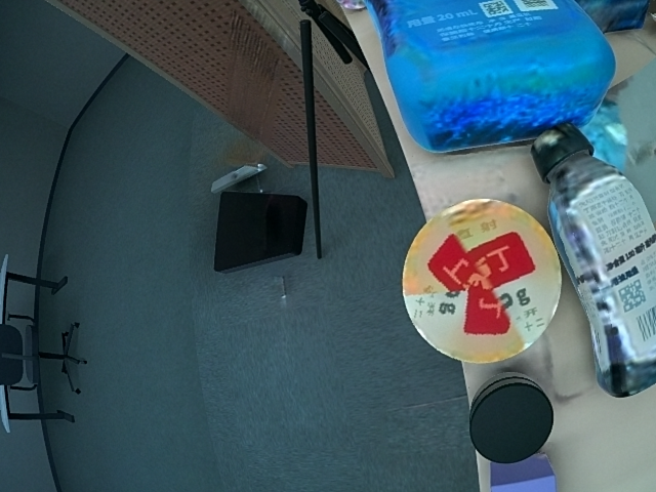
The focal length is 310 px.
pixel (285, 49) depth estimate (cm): 49.7
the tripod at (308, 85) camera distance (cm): 48.8
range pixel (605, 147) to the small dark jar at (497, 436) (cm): 16.0
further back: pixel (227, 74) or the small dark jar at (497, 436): pixel (227, 74)
